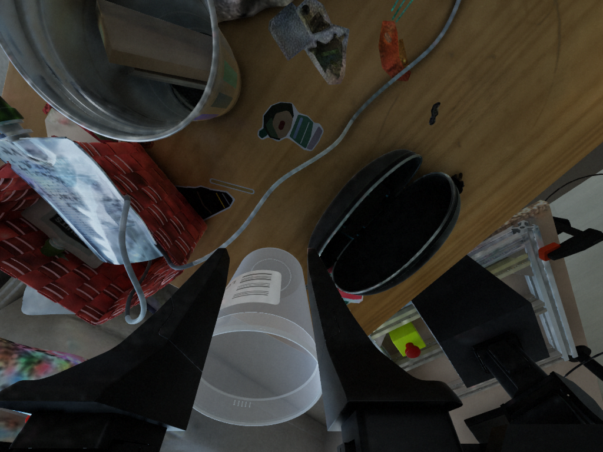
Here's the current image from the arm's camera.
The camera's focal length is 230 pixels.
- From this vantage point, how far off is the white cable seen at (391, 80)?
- It's roughly 0.207 m from the lens.
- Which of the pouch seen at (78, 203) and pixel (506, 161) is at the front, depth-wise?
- I'd say the pouch seen at (78, 203).
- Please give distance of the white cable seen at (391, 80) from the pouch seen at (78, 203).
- About 0.274 m, straight-line.
